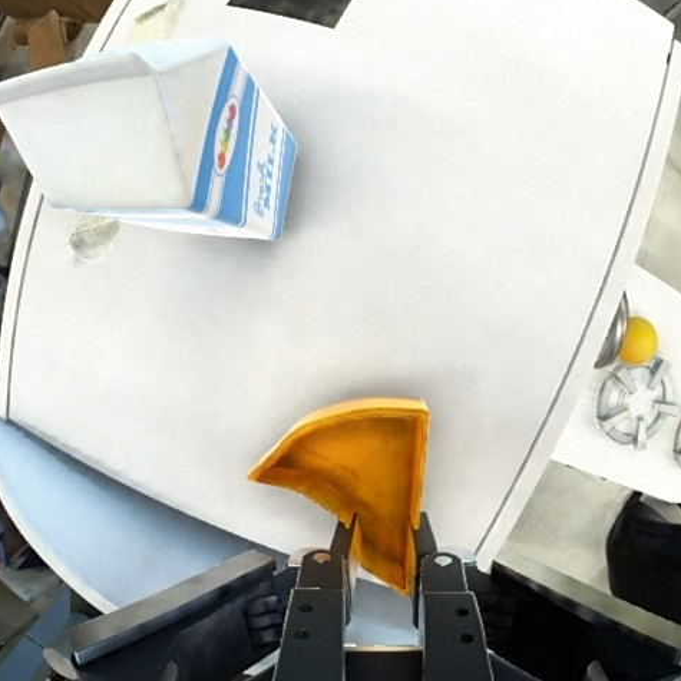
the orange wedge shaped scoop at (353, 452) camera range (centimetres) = 14.1
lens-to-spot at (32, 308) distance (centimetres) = 16.8
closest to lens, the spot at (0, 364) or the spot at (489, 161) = spot at (489, 161)
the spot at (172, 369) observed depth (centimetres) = 16.4
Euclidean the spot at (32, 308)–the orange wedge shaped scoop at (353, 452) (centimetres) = 16.2
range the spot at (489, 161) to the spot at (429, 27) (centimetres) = 6.1
